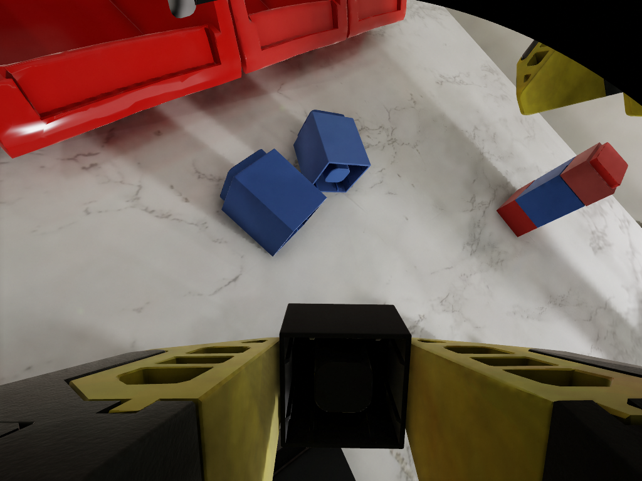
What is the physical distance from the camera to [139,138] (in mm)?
170

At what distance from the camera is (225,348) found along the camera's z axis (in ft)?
0.23

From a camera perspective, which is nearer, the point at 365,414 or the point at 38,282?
the point at 365,414

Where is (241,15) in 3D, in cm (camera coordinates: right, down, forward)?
(-4.3, -12.3, 17.3)

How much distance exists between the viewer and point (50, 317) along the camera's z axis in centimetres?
12.1

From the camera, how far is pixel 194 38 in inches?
6.30

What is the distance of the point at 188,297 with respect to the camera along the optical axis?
0.15 metres

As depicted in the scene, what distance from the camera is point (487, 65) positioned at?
468 millimetres

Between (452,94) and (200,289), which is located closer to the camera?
(200,289)

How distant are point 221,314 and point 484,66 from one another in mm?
512

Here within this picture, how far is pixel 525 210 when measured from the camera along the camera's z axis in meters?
0.28

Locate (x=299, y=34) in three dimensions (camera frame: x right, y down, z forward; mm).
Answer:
(-15, -144, 221)

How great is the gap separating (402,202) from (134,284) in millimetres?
185

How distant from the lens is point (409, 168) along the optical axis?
0.27 m

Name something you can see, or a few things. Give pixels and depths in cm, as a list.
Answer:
- black small toy brick (350,381): 7.9 cm
- blue toy brick (322,157): 18.6 cm

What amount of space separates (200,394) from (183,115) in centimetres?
19.3

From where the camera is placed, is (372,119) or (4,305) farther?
(372,119)

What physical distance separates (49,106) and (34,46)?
7.7cm
